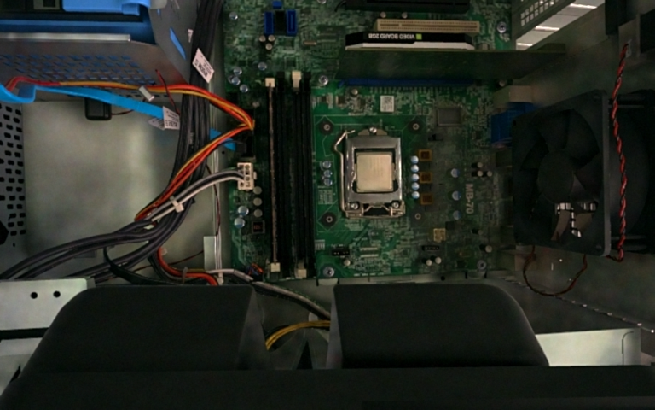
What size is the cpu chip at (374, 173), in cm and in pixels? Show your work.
Physical size ≈ 3.6 cm
Endpoints: (373, 149), (375, 193)
Apparent size = √((375 − 373)² + (193 − 149)²) = 44 px
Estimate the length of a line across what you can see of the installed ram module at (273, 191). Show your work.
Physical size ≈ 13.3 cm
Endpoints: (270, 83), (275, 264)
Apparent size = √((275 − 270)² + (264 − 83)²) = 181 px
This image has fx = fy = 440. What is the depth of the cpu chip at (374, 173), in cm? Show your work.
Distance from the camera = focal length × physical size ÷ apparent size = 440 × 3.6 ÷ 44 = 36.0 cm
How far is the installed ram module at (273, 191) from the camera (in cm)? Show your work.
Distance from the camera = focal length × physical size ÷ apparent size = 440 × 13.3 ÷ 181 = 32.3 cm
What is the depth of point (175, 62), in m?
0.260
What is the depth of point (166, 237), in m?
0.295
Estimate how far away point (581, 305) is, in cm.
28.2
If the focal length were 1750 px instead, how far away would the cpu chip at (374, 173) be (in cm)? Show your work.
Distance from the camera = focal length × physical size ÷ apparent size = 1750 × 3.6 ÷ 44 = 143.2 cm
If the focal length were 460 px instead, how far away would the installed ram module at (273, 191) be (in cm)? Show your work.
Distance from the camera = focal length × physical size ÷ apparent size = 460 × 13.3 ÷ 181 = 33.8 cm
